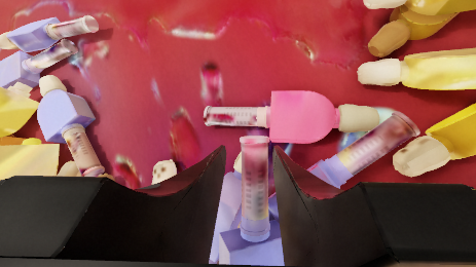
In gripper-forward terms, how far away is the yellow toy at (2, 108) from the tips?
Answer:
3.9 inches.
Which side would I find the spot at (413, 84) on relative to my fingers, left or right?
Answer:
Right.
State the distance between the gripper fingertips and the pink toy at (301, 106).
Answer:
3.3 inches.
My fingers vs the purple toy at (24, 40): how far apart, left to right?
Answer:
Left by 13.0 inches.
Approach-axis distance from fingertips to the spot at (251, 32), please.
Answer:
7.0 inches.
